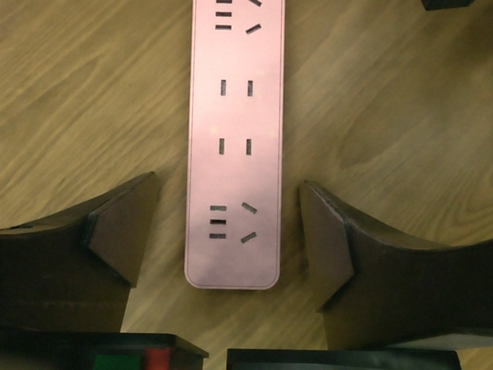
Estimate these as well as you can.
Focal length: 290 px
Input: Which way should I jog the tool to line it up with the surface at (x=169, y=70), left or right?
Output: It's left for the surface at (x=169, y=70).
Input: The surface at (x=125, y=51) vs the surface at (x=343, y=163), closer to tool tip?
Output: Nearer: the surface at (x=343, y=163)
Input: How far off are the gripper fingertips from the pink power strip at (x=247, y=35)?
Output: It measures 66 millimeters.
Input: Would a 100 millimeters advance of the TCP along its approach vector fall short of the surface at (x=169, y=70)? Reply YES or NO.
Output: NO
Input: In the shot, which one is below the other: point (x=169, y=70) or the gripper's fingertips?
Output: The gripper's fingertips appear below point (x=169, y=70) in the shot.
